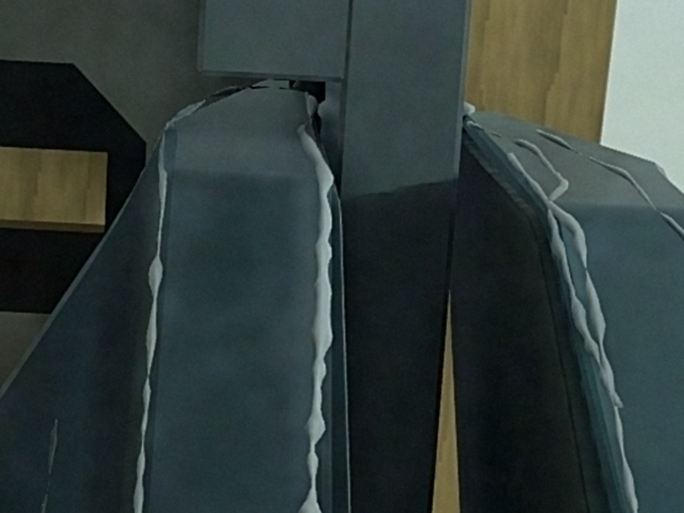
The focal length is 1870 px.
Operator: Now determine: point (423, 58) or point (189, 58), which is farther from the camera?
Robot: Point (189, 58)
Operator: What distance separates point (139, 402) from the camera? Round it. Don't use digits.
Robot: Eight centimetres
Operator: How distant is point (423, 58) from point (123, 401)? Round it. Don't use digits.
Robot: Two centimetres
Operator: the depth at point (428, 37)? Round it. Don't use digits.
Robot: Nine centimetres
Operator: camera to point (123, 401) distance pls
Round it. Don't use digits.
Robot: Eight centimetres
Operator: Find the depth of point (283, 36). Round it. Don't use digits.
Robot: Nine centimetres
